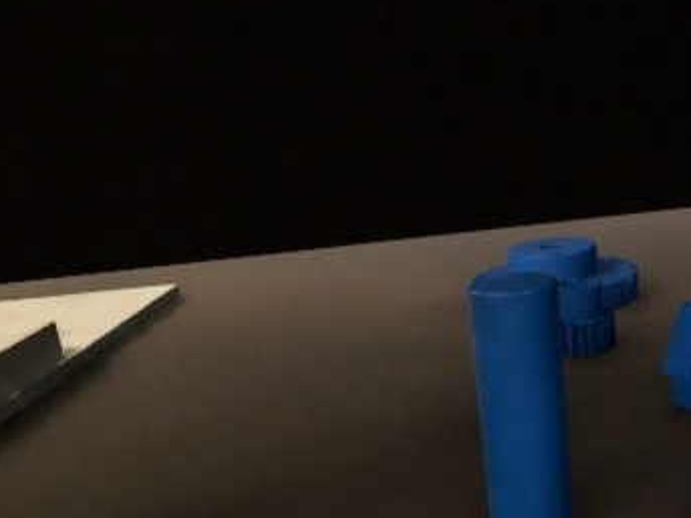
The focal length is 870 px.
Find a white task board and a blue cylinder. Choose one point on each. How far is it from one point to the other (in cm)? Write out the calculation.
White task board: pixel (1, 359), depth ≈ 26.5 cm
Blue cylinder: pixel (504, 357), depth ≈ 14.6 cm
Gap in the image plane ≈ 14.6 cm
Depth gap = 26.5 - 14.6 = 11.9 cm
Total distance = √(gap in the image plane² + depth gap²) = √(14.6² + 11.9²) = 18.8 cm
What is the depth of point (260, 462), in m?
0.214
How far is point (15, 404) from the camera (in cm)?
26.7
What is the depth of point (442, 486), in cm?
19.0
